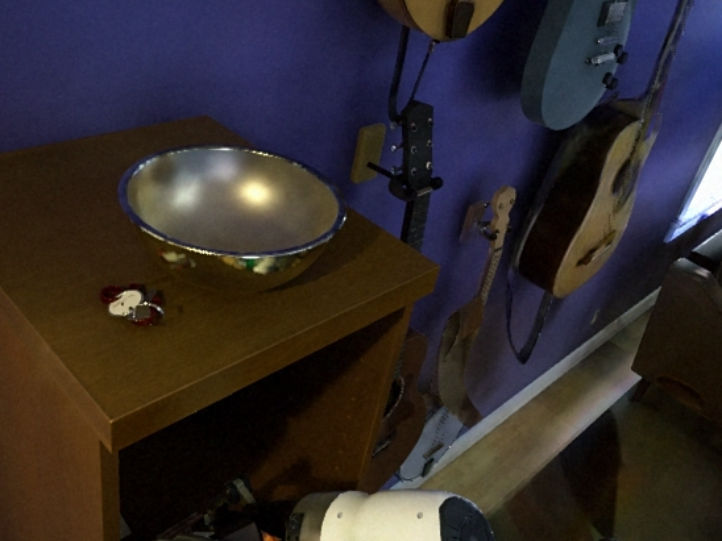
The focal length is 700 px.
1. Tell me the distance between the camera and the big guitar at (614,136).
156.5 cm
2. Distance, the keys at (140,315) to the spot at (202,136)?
37.5 cm
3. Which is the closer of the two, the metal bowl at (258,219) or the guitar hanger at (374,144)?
The metal bowl
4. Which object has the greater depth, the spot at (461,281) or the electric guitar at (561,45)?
The spot at (461,281)
